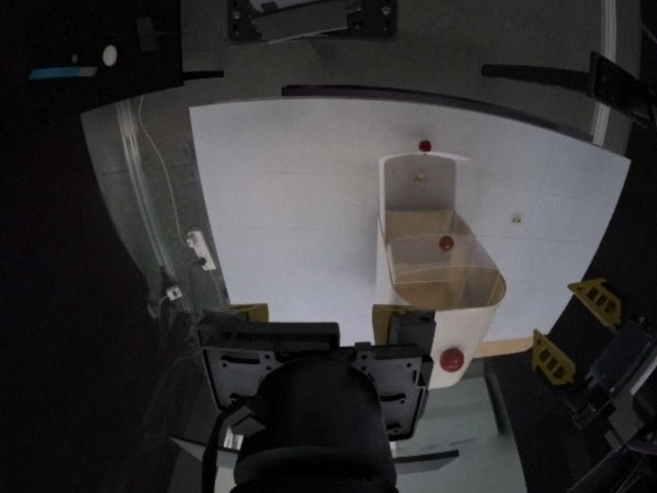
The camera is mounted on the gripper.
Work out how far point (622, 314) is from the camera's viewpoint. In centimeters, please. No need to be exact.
Measured from the camera, point (622, 314) is 13 centimeters away.
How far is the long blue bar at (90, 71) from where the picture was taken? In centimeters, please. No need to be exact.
Measured from the camera, the long blue bar at (90, 71) is 45 centimeters away.
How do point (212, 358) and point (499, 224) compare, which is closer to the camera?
Of the two, point (212, 358) and point (499, 224), the one nearest the camera is point (212, 358).
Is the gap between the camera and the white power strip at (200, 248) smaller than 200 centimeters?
yes
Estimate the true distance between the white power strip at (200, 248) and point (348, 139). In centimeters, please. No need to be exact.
Measured in 3D, the distance from the white power strip at (200, 248) to point (348, 139) is 101 centimeters.
